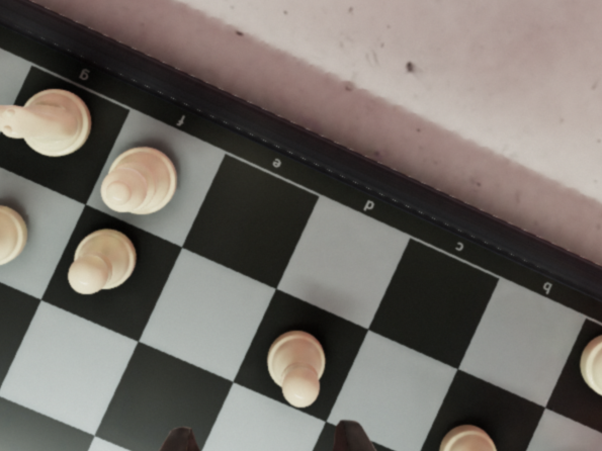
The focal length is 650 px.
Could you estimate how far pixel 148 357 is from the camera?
179mm

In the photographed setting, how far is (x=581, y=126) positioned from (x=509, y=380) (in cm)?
7.8

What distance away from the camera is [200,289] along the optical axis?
0.177m

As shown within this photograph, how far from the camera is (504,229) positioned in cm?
17.8

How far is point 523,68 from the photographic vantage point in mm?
193

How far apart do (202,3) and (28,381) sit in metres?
0.113

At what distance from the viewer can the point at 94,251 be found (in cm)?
15.8

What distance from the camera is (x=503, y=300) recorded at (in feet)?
0.601

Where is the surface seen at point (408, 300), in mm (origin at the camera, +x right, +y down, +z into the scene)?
(29, 20, 181)

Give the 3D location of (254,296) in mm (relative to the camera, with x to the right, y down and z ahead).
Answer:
(-12, 18, 178)

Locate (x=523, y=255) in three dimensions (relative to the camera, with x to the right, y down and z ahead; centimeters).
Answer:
(6.0, 0.7, 17.9)

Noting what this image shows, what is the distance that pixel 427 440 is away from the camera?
0.188 m

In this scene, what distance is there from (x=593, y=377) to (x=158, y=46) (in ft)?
0.498

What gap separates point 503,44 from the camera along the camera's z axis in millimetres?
192

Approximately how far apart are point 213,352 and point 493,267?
79 mm

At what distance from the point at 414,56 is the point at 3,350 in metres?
0.139

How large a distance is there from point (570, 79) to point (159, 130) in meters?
0.123

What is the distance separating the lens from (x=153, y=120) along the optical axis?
0.169 meters
